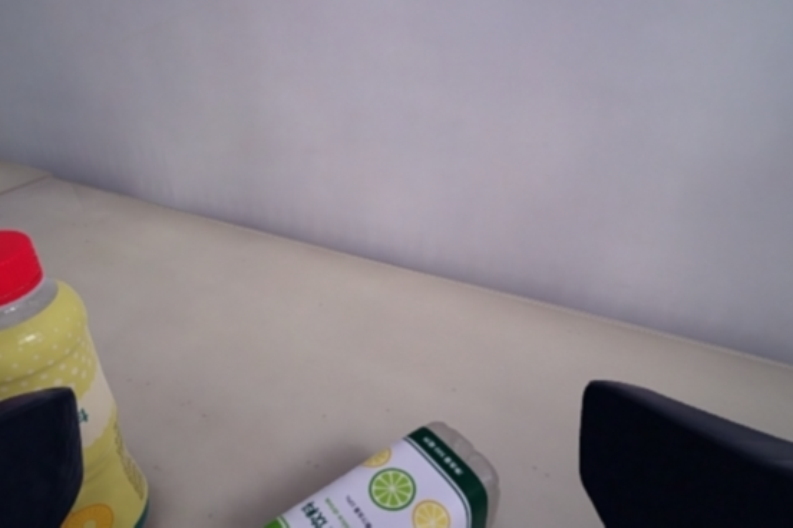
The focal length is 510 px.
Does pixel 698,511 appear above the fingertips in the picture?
No.
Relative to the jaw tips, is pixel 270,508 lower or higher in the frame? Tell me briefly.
In the frame, pixel 270,508 appears lower than the jaw tips.
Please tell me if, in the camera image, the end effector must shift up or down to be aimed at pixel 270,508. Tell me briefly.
Down in the wrist-cam view.
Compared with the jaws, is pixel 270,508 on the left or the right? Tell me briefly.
Left, I think.
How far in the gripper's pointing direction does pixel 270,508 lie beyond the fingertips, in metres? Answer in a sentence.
It's 0.200 m.
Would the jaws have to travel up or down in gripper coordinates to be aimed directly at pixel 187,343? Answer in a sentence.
In the gripper frame, the vertical direction toward pixel 187,343 is down.
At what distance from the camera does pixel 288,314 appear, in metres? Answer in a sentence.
The depth is 0.501 m.
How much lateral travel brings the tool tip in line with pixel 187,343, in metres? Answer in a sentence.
That's 0.140 m to the left.
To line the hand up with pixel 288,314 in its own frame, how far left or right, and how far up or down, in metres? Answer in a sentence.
Go 0.051 m to the left and 0.096 m down.
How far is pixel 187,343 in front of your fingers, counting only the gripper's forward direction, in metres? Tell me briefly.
Approx. 0.352 m.
